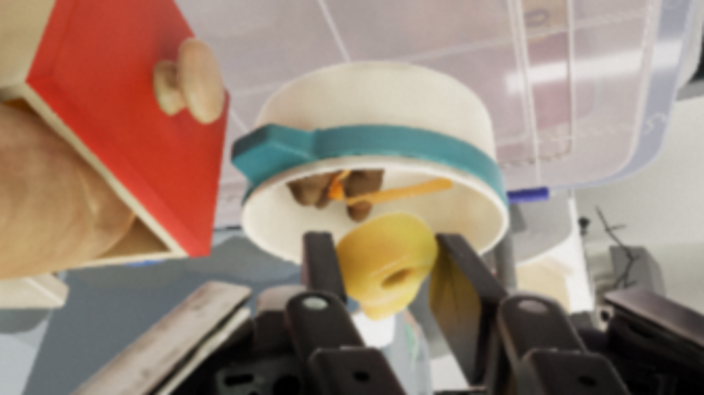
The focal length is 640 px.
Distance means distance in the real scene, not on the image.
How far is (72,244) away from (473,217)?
20.8 centimetres

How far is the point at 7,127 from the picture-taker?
16.8 cm

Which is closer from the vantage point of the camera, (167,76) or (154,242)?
(167,76)

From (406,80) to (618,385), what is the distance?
0.644 feet

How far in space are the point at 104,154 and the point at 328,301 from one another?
0.112m

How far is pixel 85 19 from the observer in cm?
19.0

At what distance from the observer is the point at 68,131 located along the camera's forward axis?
19.1cm

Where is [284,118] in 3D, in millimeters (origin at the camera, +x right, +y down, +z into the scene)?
(-31, -36, 289)

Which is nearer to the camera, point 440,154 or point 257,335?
point 257,335

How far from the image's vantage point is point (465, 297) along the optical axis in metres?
0.150

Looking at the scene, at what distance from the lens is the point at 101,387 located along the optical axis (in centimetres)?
8.8

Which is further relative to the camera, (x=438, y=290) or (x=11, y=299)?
(x=11, y=299)

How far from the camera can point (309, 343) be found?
113mm

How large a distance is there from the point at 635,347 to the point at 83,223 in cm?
16.1

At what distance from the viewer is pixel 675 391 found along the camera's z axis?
13.1 centimetres

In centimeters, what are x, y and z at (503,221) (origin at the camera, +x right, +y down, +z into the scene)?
(6.6, 1.0, 30.4)

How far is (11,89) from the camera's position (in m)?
0.174
